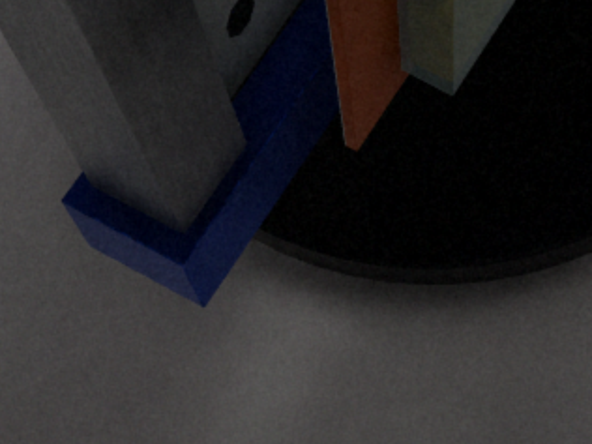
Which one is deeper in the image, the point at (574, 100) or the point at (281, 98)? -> the point at (574, 100)
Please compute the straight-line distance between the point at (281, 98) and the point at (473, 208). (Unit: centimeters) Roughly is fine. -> 6 cm
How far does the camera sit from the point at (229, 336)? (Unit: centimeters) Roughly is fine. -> 34 cm
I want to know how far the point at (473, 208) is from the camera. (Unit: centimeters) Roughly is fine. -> 33 cm
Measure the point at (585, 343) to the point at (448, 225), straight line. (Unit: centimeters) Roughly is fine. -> 4 cm
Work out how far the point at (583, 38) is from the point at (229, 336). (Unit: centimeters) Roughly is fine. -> 10 cm
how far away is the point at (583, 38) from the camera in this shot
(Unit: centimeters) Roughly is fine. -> 34 cm
